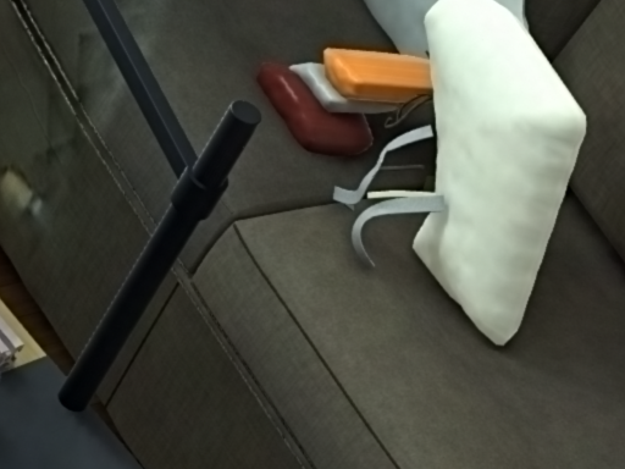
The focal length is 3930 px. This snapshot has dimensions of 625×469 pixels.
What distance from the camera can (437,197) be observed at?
5.186 m

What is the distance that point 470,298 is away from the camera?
519.1 centimetres

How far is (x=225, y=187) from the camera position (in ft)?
13.552

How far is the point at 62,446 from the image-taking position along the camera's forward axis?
4.300 meters

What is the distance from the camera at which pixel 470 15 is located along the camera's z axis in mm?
5139

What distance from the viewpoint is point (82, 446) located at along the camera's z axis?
431.3 cm

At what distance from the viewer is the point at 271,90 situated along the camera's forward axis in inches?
210.12
